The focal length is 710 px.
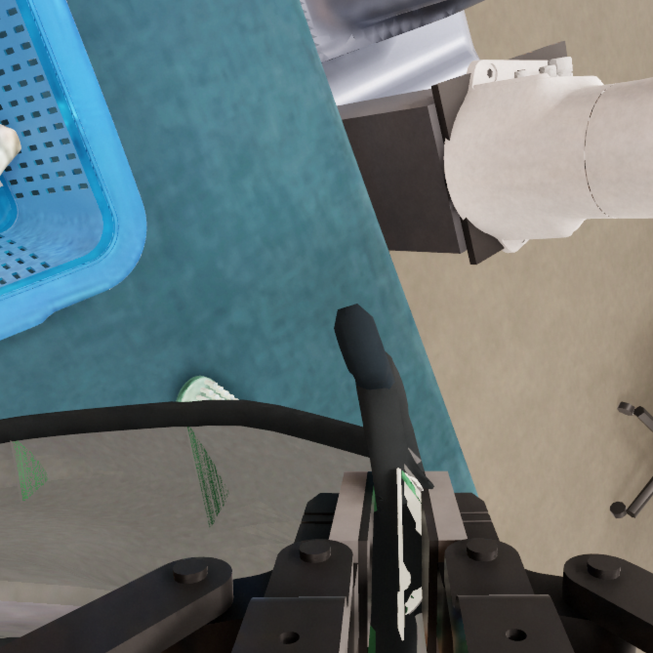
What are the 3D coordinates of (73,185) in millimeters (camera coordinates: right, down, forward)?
(-129, -72, 394)

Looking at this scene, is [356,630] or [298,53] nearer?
[356,630]

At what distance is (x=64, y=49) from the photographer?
0.365m

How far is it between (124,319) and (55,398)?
0.066 meters

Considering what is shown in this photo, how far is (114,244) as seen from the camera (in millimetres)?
386

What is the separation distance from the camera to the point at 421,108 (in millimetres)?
643

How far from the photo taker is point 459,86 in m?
0.646

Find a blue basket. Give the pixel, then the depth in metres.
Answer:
(84, 257), 0.385 metres

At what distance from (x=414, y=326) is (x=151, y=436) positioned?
0.424 metres

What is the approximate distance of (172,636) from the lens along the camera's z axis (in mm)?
97

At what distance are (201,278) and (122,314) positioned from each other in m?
0.061

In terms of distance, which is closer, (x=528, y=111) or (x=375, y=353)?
(x=375, y=353)

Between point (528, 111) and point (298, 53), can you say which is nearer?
point (298, 53)

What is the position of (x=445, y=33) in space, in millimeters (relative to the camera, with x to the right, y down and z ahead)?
(192, -458, 1120)

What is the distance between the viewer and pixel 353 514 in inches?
5.07

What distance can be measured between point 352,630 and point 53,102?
0.334 metres

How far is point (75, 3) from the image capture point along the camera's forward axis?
1.495 ft

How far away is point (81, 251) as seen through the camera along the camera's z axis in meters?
0.390
